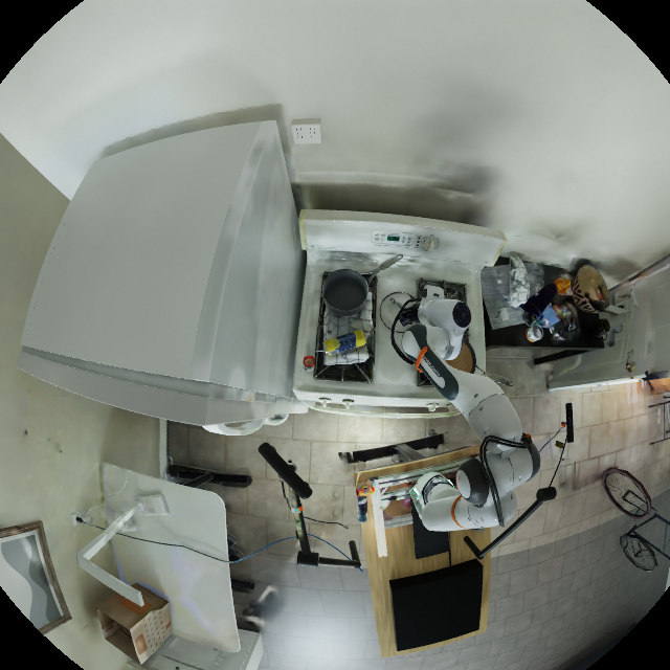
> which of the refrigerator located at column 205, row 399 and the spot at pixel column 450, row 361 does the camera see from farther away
the spot at pixel column 450, row 361
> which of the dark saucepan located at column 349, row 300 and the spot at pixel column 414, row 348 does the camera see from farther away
the dark saucepan located at column 349, row 300
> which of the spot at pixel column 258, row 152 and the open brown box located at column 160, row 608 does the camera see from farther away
the open brown box located at column 160, row 608
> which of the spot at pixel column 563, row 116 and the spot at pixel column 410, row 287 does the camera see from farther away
the spot at pixel column 410, row 287
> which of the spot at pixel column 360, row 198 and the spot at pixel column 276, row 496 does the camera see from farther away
the spot at pixel column 276, row 496
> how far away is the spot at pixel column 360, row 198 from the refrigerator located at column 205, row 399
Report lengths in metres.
0.978m
